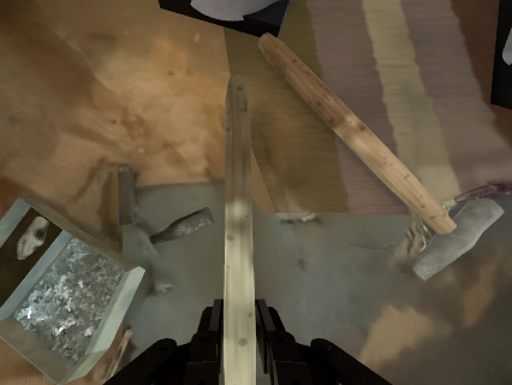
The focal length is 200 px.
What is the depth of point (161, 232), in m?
0.207
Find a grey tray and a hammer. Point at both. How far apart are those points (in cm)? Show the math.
Grey tray: at (12, 279), depth ≈ 20.7 cm
Hammer: at (307, 83), depth ≈ 23.4 cm
Offset in the image plane ≈ 39.2 cm
Depth offset = 23.4 − 20.7 = 2.7 cm
Total distance = √(offset in the image plane² + depth offset²) = √(39.2² + 2.7²) = 39.3 cm
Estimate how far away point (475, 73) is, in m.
0.265
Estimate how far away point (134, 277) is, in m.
0.202
